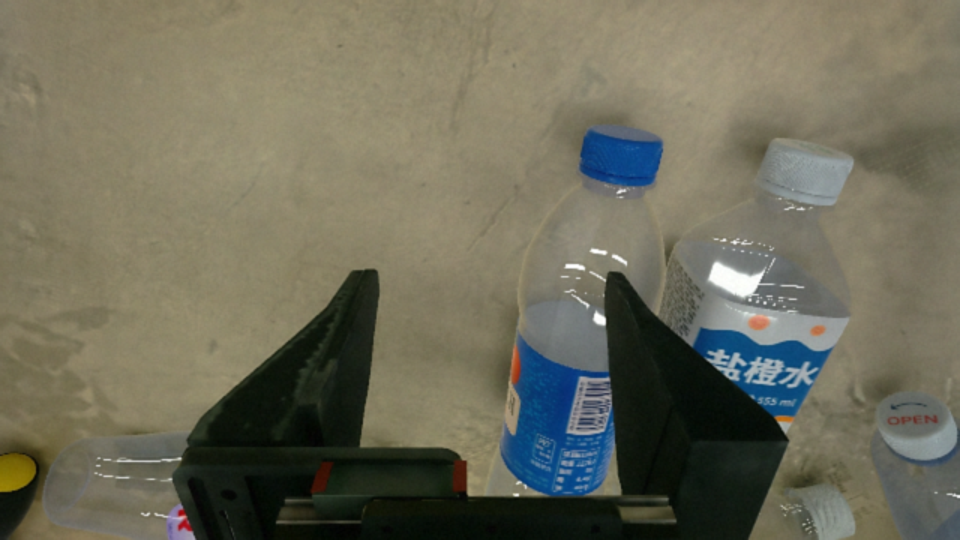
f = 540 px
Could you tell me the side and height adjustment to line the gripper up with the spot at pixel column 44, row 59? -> left: 18.2 cm / up: 7.1 cm
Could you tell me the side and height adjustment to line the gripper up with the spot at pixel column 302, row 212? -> left: 8.6 cm / up: 0.3 cm
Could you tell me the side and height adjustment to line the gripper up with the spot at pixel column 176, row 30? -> left: 12.5 cm / up: 8.2 cm
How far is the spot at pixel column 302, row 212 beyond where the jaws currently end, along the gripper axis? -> ~7.5 cm
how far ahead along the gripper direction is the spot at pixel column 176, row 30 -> ~7.7 cm
